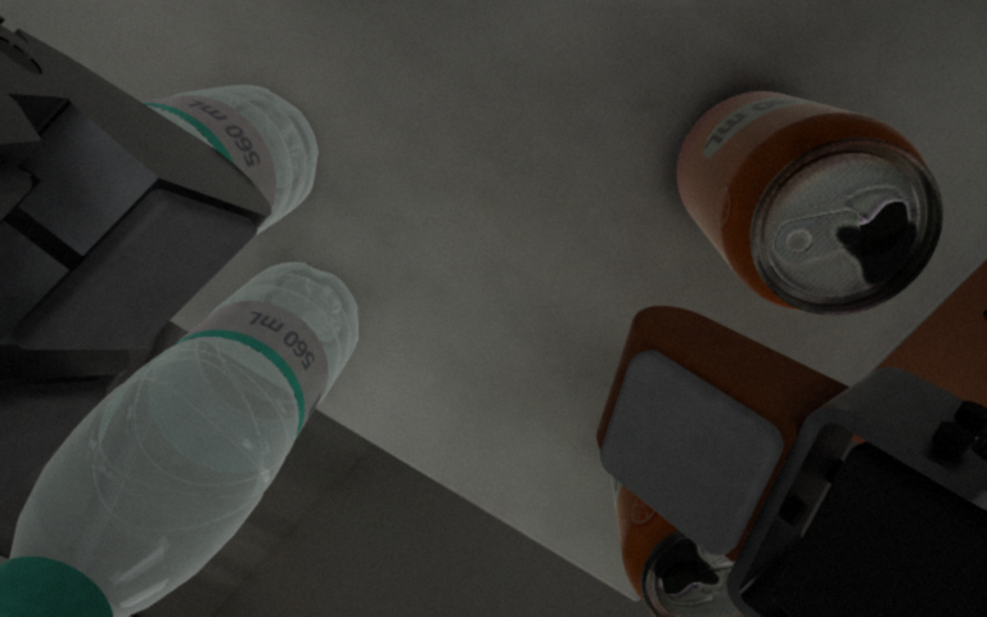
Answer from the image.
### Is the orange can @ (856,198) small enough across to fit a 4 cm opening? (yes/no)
no

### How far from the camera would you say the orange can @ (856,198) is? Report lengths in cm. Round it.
21 cm

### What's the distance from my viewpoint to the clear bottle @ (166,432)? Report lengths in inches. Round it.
8 in

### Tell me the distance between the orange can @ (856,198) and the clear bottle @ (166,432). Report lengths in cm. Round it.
22 cm

